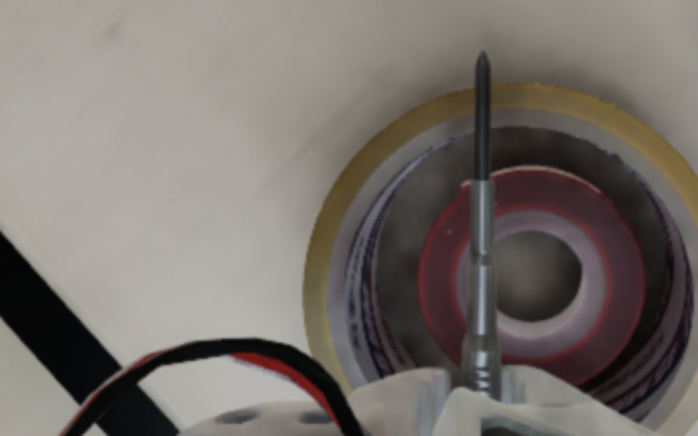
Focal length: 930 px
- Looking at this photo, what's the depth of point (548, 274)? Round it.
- 24 cm
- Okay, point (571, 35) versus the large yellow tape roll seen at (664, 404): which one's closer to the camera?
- the large yellow tape roll seen at (664, 404)
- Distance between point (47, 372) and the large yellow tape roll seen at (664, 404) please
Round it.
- 17 cm
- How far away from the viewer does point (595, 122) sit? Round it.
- 19 cm
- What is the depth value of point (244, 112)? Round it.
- 25 cm
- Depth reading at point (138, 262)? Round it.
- 26 cm
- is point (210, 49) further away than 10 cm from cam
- yes
